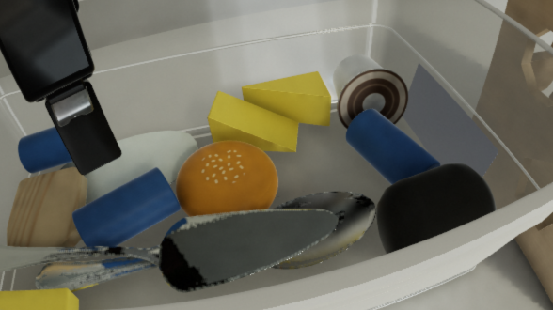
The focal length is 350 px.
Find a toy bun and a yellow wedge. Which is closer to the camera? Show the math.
Toy bun: at (228, 189), depth ~ 18.8 cm
Yellow wedge: at (242, 118), depth ~ 23.2 cm
Compare the depths: 18.8 < 23.2
Closer to the camera: toy bun
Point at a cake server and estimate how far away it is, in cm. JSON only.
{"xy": [237, 250], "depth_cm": 16.0}
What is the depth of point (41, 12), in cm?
8.5
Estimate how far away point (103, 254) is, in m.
0.15
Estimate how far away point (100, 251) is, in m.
0.15
